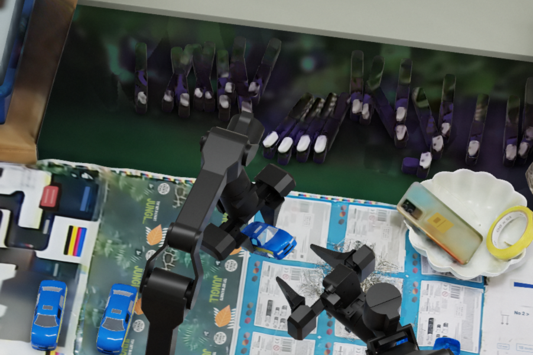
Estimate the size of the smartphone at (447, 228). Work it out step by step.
Real size ≈ 16.3 cm
Edge pixels: (405, 193), (475, 252)
Size in pixels = √((475 − 405)² + (252 − 193)²) = 92 px
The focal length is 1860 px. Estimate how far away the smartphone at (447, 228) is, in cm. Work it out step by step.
Depth = focal length × real size ÷ size in pixels = 1860 × 16.3 ÷ 92 = 329.5 cm
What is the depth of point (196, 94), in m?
3.446
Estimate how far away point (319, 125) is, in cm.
343.2
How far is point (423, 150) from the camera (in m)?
3.448
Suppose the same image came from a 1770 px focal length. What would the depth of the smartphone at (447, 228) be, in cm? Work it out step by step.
Depth = focal length × real size ÷ size in pixels = 1770 × 16.3 ÷ 92 = 313.6 cm
